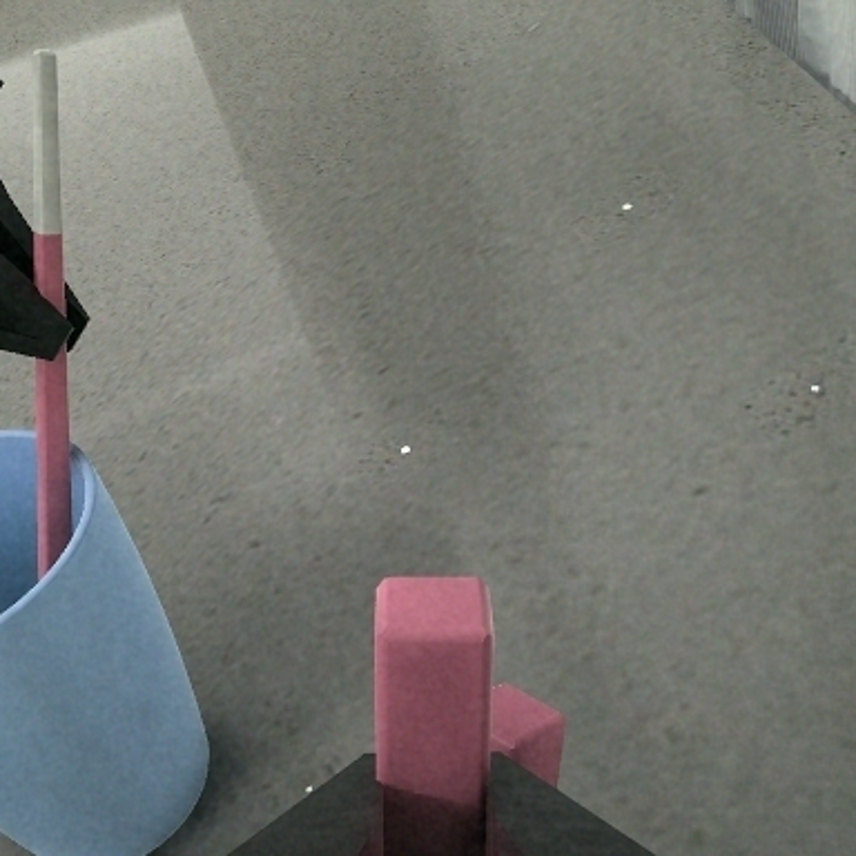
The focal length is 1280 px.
[request] In the wrist camera, up or down from the end effector centerline, how far is the stick at (45, 112)?
Options: up by 2.9 cm | down by 2.9 cm
[reply] up by 2.9 cm
[request] Looking at the image, does the stick at (45, 112) sit to the right of the end effector?
Options: No | Yes
[reply] No
[request] Would the stick at (45, 112) remain out ahead of the end effector after it moves 10 cm forward?
Options: Yes | No
[reply] Yes
